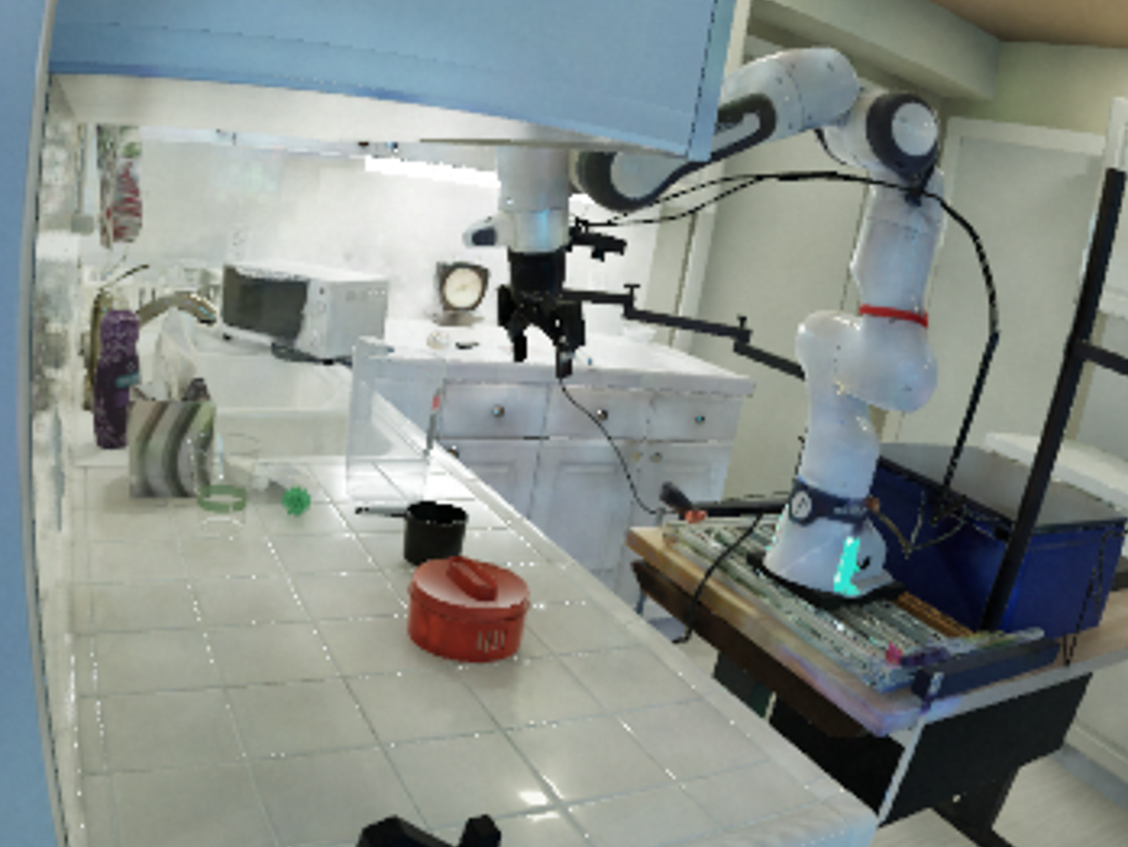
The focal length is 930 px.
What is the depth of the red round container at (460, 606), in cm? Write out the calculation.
Actual span: about 12.0 cm
Opposite edges: (408, 609), (530, 609)
Apparent span = 530 - 408 = 122 px
Distance = focal length * actual span / apparent span = 930 * 12.0 / 122 = 91.5 cm
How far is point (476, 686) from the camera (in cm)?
85.7
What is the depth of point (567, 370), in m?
1.159
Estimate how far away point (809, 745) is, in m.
1.593
